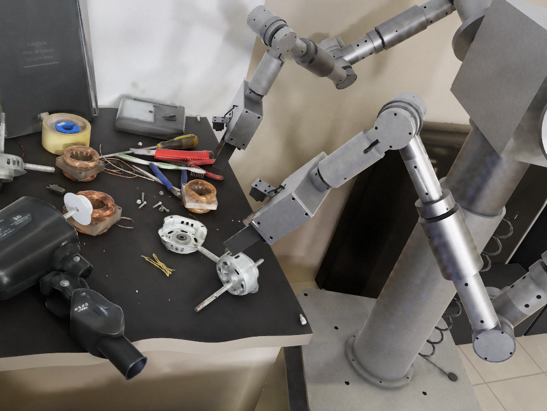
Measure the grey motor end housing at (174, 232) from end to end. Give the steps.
Real span ~ 8.5 cm
Edge pixels: (159, 227), (203, 242)
Apparent span = sqrt((203 - 159)**2 + (242 - 227)**2) = 46 px
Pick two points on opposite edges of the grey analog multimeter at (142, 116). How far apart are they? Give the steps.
Real span ~ 15.9 cm
Edge pixels: (118, 112), (184, 124)
Apparent span = sqrt((184 - 118)**2 + (124 - 112)**2) = 67 px
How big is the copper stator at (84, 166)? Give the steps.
Real span ~ 8.0 cm
Edge pixels: (67, 148), (94, 178)
Apparent span = sqrt((94 - 67)**2 + (178 - 148)**2) = 40 px
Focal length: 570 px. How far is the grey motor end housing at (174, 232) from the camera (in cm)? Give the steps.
Distance from the camera = focal length * real span / apparent span = 570 * 8.5 / 46 = 105.3 cm
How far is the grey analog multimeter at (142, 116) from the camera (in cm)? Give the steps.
Distance from the camera = focal length * real span / apparent span = 570 * 15.9 / 67 = 135.3 cm
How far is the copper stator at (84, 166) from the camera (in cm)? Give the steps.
Distance from the camera = focal length * real span / apparent span = 570 * 8.0 / 40 = 114.0 cm
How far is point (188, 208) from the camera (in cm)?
115.9
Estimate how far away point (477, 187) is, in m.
1.165
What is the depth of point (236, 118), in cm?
114.1
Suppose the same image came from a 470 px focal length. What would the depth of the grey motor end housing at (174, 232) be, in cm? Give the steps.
Distance from the camera = focal length * real span / apparent span = 470 * 8.5 / 46 = 86.8 cm
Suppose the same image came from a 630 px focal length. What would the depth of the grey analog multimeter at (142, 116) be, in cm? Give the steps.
Distance from the camera = focal length * real span / apparent span = 630 * 15.9 / 67 = 149.5 cm
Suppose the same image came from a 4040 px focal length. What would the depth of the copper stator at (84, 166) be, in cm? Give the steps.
Distance from the camera = focal length * real span / apparent span = 4040 * 8.0 / 40 = 808.0 cm
